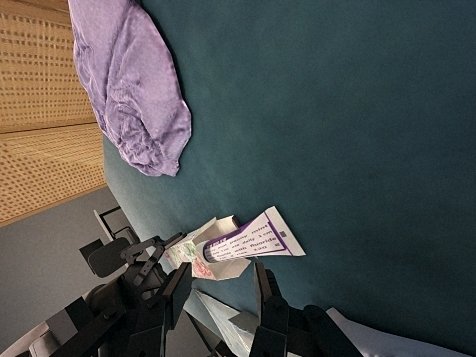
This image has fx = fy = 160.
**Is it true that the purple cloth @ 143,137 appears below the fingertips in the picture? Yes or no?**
no

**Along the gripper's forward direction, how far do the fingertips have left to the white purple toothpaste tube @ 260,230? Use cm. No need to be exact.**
3 centimetres

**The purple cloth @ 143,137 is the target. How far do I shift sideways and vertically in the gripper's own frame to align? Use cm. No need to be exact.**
10 centimetres to the left and 12 centimetres up

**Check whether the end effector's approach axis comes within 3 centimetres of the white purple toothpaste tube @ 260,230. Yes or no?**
no

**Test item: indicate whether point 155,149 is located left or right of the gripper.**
left

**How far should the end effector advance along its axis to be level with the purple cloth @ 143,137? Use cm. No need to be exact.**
7 centimetres

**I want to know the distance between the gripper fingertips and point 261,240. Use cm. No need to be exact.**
5 centimetres

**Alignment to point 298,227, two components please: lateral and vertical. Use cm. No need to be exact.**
7 centimetres to the right and 3 centimetres up

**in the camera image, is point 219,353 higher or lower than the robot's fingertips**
lower

